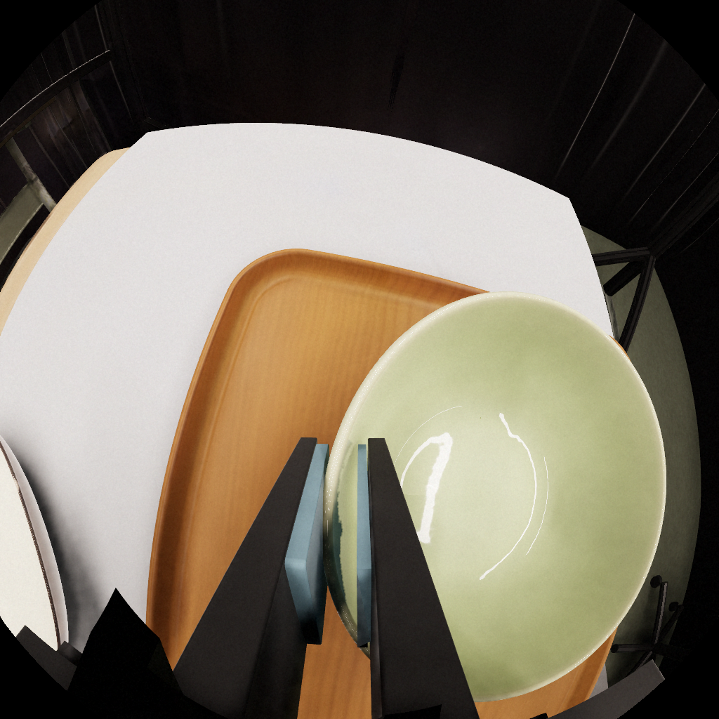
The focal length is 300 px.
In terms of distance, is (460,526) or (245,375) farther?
(245,375)

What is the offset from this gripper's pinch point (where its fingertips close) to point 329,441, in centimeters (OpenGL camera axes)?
(-0.9, -0.2, -5.7)

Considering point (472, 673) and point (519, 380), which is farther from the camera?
point (519, 380)

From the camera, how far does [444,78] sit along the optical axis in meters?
0.770

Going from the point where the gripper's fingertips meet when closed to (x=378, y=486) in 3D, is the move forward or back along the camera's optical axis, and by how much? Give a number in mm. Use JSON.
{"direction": "back", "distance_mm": 22}

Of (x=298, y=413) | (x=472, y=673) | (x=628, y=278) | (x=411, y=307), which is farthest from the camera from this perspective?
(x=628, y=278)

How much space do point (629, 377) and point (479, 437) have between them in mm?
68

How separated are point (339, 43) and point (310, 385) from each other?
1.206m

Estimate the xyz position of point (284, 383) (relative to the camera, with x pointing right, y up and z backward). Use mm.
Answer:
(-35, -11, -139)

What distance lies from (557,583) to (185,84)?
5.550 ft

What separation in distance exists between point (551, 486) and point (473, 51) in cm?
134.6

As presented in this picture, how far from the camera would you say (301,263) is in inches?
6.14

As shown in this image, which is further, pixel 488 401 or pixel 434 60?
pixel 434 60

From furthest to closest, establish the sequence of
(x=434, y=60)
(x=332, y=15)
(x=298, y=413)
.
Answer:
(x=434, y=60) > (x=332, y=15) > (x=298, y=413)

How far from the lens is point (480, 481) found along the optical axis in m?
0.114

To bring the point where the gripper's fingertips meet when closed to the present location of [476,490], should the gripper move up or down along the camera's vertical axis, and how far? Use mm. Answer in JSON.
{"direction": "down", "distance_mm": 20}

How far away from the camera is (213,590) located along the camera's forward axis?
9.9 cm

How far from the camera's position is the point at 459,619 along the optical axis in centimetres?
7.8

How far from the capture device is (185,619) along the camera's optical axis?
0.090 m

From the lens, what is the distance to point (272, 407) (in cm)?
13.4

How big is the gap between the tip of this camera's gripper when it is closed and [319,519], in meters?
0.025

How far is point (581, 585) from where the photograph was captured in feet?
0.229

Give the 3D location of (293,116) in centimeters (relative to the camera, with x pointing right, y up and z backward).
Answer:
(-26.6, 98.4, -94.4)

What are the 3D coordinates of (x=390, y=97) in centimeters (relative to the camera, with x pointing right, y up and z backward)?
(11.6, 99.5, -85.2)

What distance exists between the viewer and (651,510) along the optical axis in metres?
0.065

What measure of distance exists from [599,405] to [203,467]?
17.1 centimetres

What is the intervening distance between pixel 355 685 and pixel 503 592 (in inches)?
3.40
